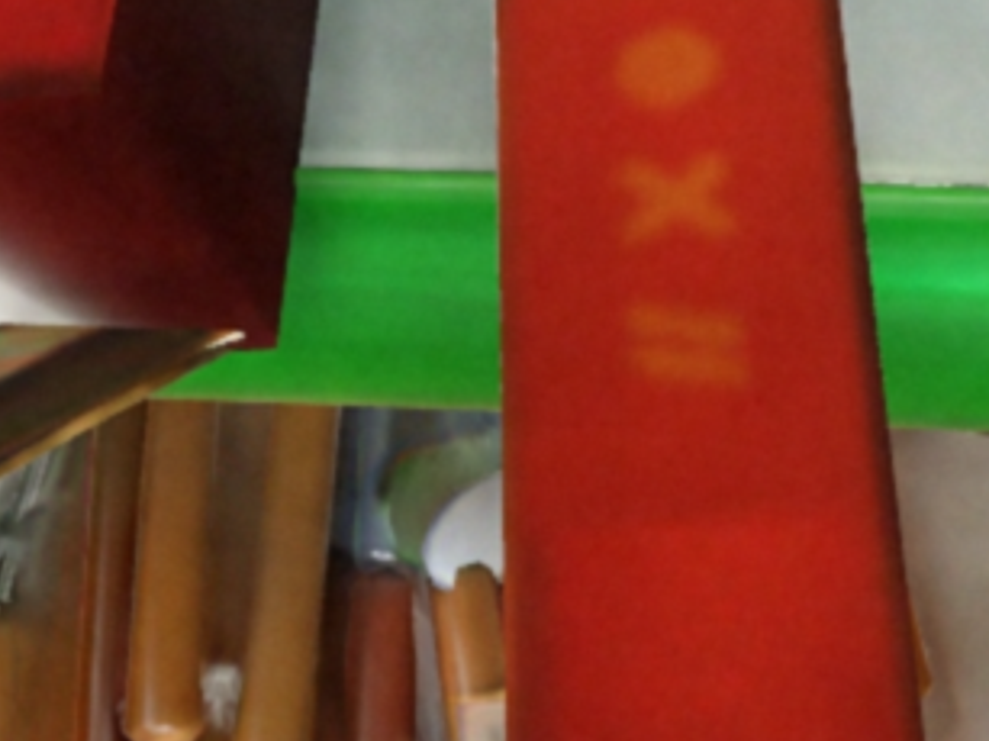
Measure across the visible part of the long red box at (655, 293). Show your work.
Actual size ≈ 2.9 cm
Opposite edges: (499, 296), (872, 290)
Size in pixels = sqrt((872 - 499)^2 + (296 - 290)^2) = 373 px
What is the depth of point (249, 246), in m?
0.155
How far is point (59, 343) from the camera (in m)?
0.142
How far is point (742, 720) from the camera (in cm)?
9.8
